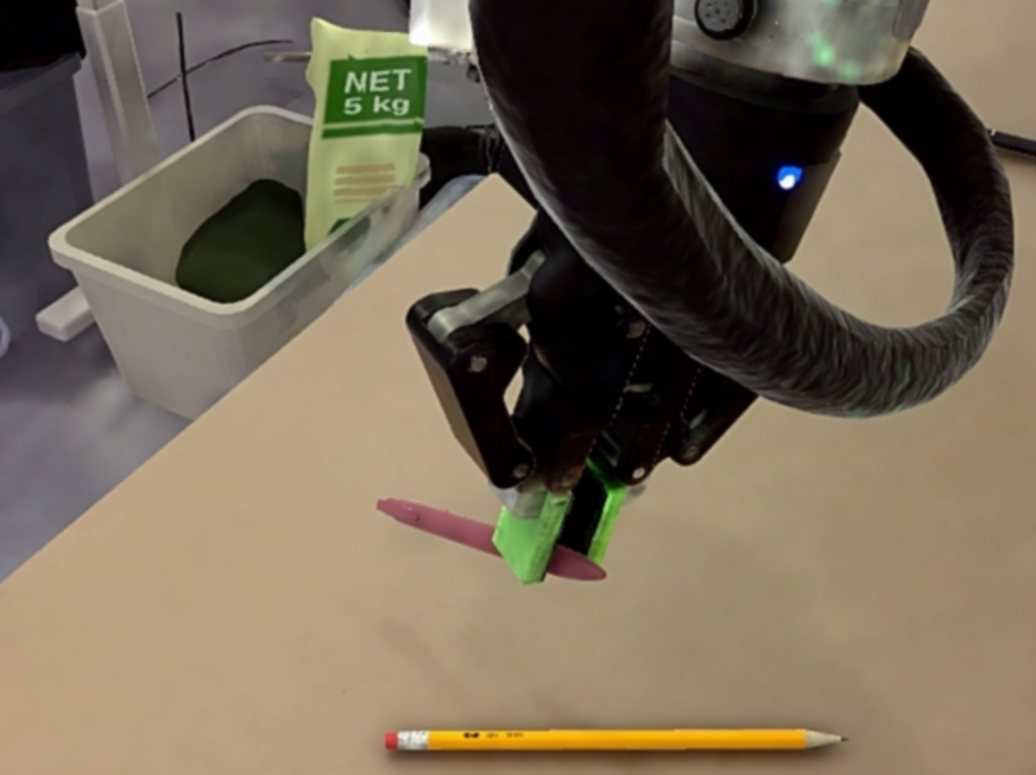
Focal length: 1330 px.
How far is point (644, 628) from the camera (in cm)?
57.4
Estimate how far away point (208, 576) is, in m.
0.597
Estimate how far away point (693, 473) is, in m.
0.645
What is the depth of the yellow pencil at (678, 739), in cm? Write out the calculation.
Real size ≈ 18.3 cm
Edges: (385, 741), (848, 738)
Size in pixels = sqrt((848 - 385)^2 + (741 - 738)^2) = 463 px
Distance = focal length * real size / size in pixels = 1330 * 18.3 / 463 = 52.6 cm
